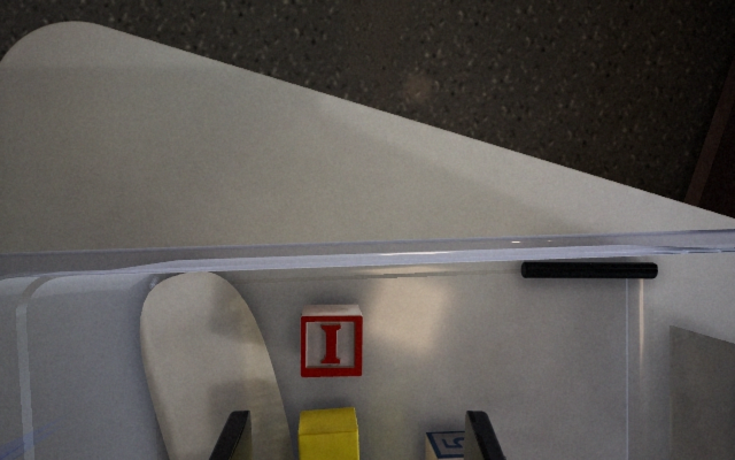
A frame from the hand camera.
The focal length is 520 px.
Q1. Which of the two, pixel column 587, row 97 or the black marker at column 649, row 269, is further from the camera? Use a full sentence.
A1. Of the pair pixel column 587, row 97 and the black marker at column 649, row 269, the one farther out is pixel column 587, row 97.

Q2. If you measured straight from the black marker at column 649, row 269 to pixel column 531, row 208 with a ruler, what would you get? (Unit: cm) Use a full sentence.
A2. The 3D distance between the black marker at column 649, row 269 and pixel column 531, row 208 comes to 7.2 cm.

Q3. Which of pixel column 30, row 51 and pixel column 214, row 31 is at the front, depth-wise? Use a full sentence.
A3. Checking pixel column 30, row 51 against pixel column 214, row 31, the one with less depth is pixel column 30, row 51.

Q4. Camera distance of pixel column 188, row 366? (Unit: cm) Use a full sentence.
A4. Pixel column 188, row 366 lies at roughly 26.9 cm from the camera.

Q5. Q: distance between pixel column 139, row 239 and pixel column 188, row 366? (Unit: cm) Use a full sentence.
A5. Measured point to point, pixel column 139, row 239 and pixel column 188, row 366 are 7.1 cm apart.

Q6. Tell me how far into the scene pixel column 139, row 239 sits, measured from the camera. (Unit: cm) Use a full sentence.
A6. From the viewpoint of this photo, pixel column 139, row 239 is 27.2 cm away.

